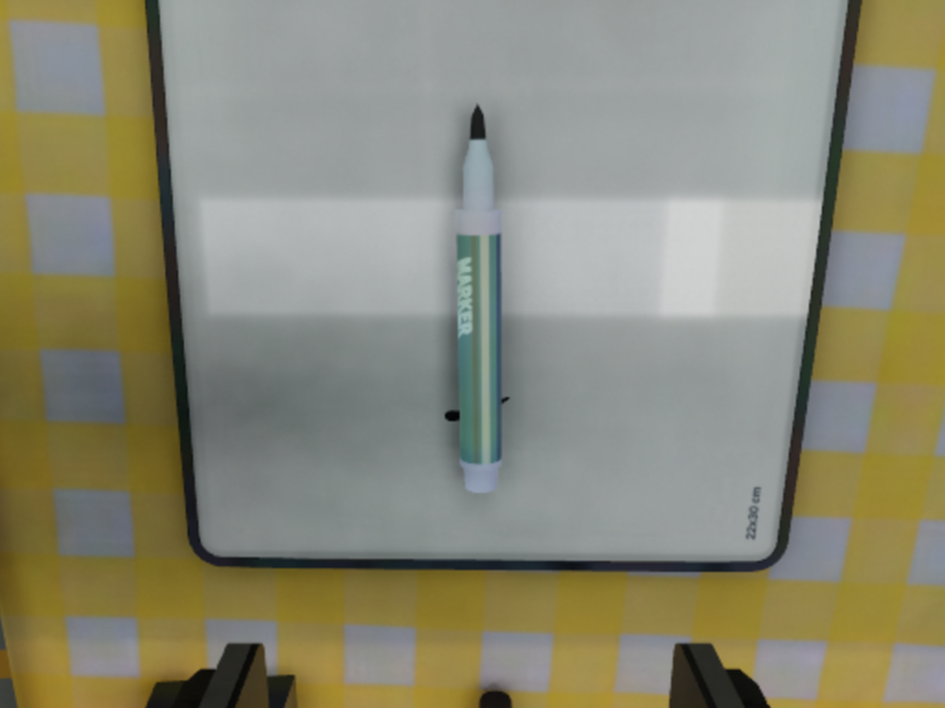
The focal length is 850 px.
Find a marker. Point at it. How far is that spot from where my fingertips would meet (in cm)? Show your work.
Where the fingertips would meet: pixel (468, 663), depth ≈ 18.5 cm
Marker: pixel (475, 320), depth ≈ 28.7 cm
Forward = object depth − fingertip depth = 28.7 − 18.5 = 10.2 cm
Right of the fingertips ≈ 0.4 cm
Down from the fingertips ≈ -8.4 cm
Straight-line distance = √(forward² + right² + down²) = √(10.2² + 0.4² + (-8.4)²) = 13.2 cm
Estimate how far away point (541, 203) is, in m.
0.291
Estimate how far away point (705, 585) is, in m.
0.338
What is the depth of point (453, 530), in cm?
32.5
